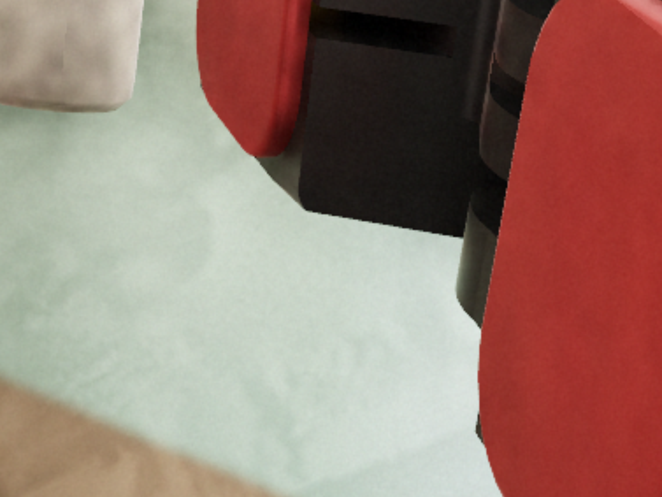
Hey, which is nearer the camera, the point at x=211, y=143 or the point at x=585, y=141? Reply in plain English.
The point at x=211, y=143 and the point at x=585, y=141 differ in depth, and the closer of them is the point at x=585, y=141.
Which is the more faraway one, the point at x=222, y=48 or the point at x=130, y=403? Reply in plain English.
Given the point at x=222, y=48 and the point at x=130, y=403, the farther one from the lens is the point at x=130, y=403.
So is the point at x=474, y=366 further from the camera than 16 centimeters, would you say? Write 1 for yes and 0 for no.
1
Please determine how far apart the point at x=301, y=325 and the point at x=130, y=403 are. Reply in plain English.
The distance of the point at x=301, y=325 from the point at x=130, y=403 is about 3.0 centimeters.
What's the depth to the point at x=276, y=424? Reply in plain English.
The distance between the lens and the point at x=276, y=424 is 23.2 centimeters.
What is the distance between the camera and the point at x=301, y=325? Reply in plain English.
The distance from the camera to the point at x=301, y=325 is 22.8 centimeters.
